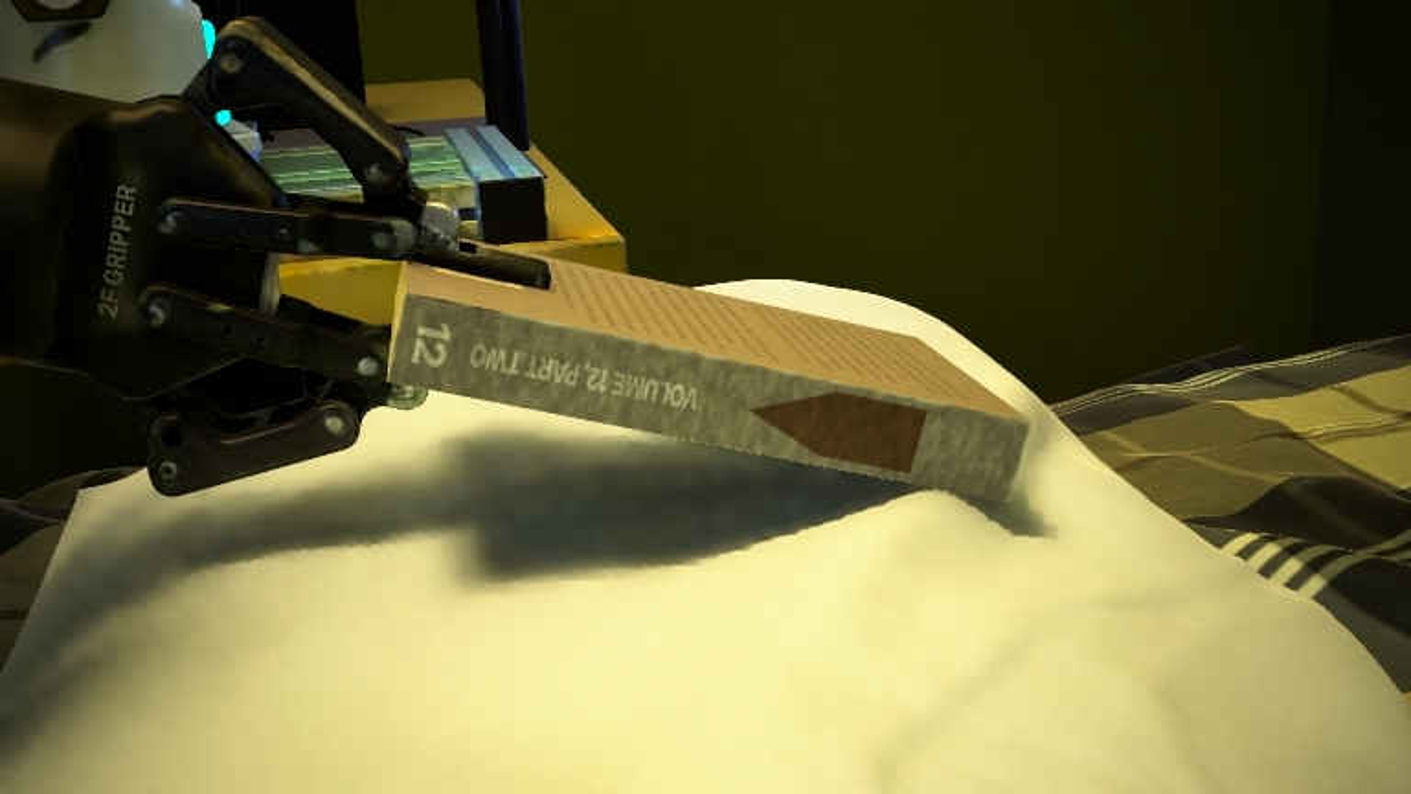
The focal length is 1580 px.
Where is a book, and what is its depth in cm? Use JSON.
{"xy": [590, 342], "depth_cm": 40.4}
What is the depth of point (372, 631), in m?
0.412
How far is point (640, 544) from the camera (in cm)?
45.1
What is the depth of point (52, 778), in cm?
36.9
